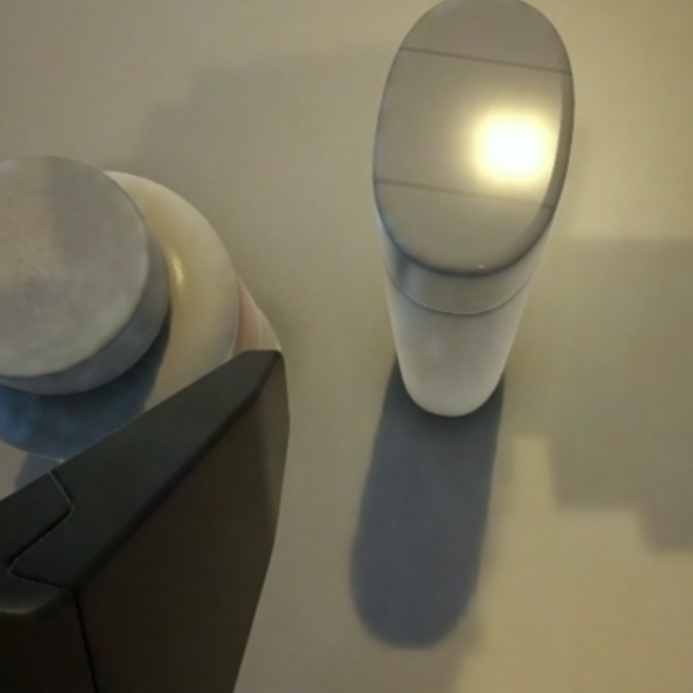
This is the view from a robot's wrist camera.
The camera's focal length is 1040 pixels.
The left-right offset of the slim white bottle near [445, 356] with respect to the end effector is 0.9 centimetres to the left.
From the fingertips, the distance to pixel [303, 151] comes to 17.8 centimetres.
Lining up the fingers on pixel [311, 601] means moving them 4.2 centimetres to the left and 11.1 centimetres down.
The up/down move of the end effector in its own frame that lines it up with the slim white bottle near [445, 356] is 3.2 centimetres down.
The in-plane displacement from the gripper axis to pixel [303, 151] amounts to 4.8 centimetres to the left and 2.4 centimetres down.
